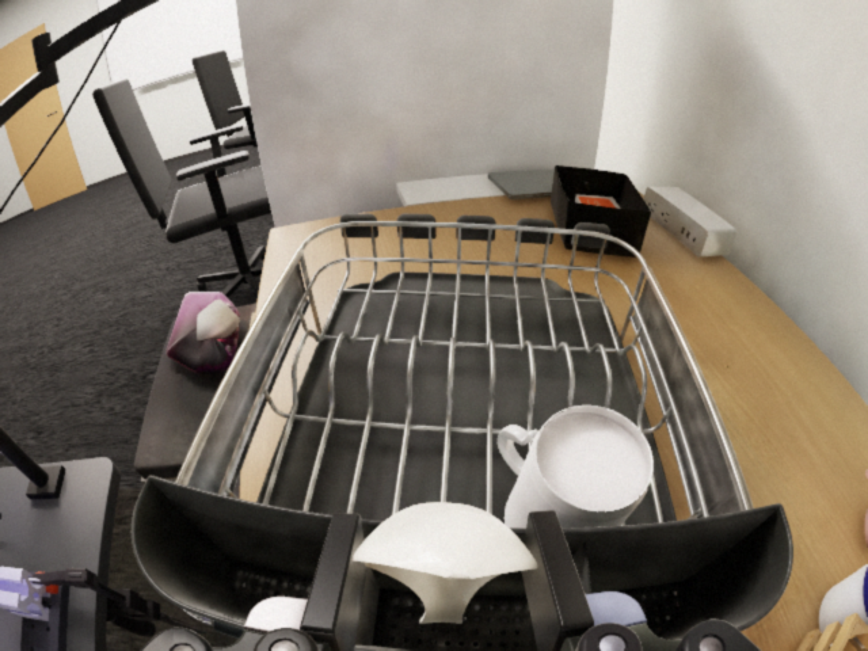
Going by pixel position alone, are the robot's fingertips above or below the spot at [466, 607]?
Above.

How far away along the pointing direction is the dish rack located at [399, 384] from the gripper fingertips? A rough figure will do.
About 25 centimetres.

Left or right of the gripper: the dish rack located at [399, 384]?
Left.

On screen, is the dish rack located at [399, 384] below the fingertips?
No.

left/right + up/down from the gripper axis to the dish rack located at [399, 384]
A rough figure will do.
Left: 3 centimetres, down: 6 centimetres.

